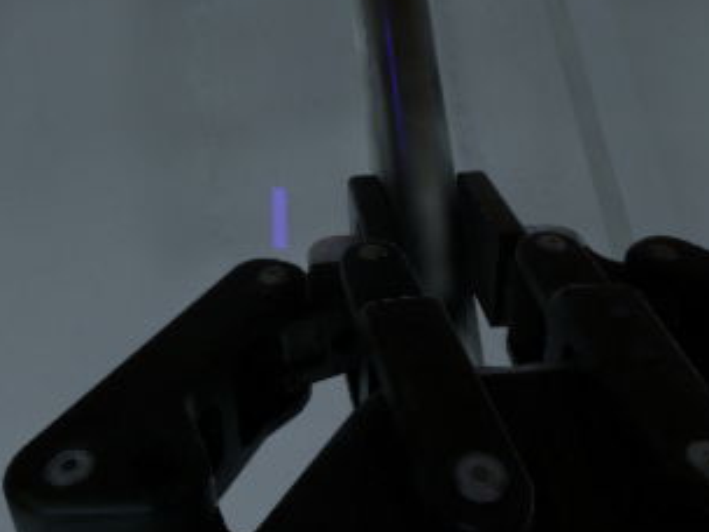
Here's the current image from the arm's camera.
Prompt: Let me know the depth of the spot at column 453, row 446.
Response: 0.079 m.

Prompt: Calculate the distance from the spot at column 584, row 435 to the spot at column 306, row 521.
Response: 0.037 m.

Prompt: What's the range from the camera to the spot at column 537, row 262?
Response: 0.123 m.

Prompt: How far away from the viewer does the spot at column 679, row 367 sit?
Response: 0.092 m.

